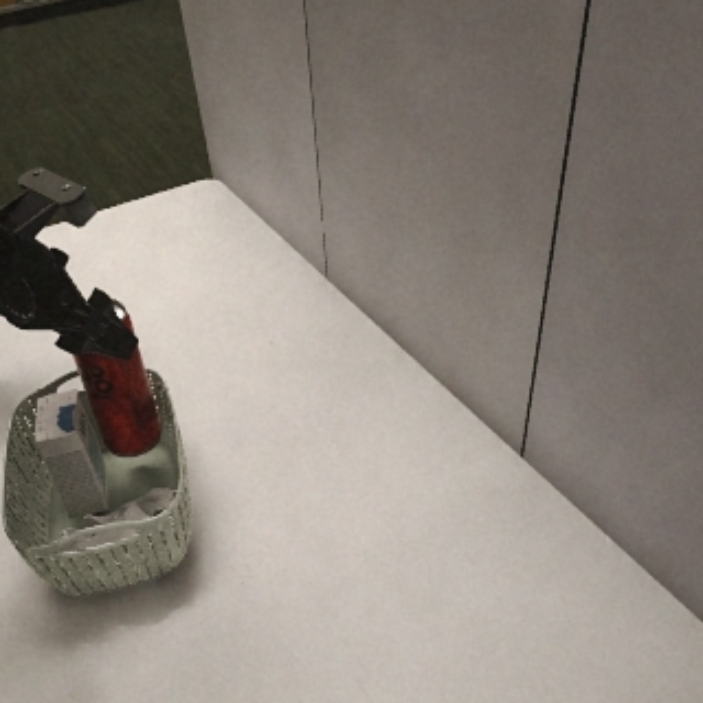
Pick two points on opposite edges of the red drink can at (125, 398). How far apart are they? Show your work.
Physical size ≈ 5.5 cm
Endpoints: (92, 409), (151, 390)
Size in pixels = √((151 - 92)² + (409 - 390)²) = 62 px
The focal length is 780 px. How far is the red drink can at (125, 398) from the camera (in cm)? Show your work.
Depth = focal length × physical size / size in pixels = 780 × 5.5 / 62 = 69.2 cm
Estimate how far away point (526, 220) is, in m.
0.64
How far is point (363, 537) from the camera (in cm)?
72.4
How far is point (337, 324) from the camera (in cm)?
97.4
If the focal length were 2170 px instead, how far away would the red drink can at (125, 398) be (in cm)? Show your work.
Depth = focal length × physical size / size in pixels = 2170 × 5.5 / 62 = 192.5 cm
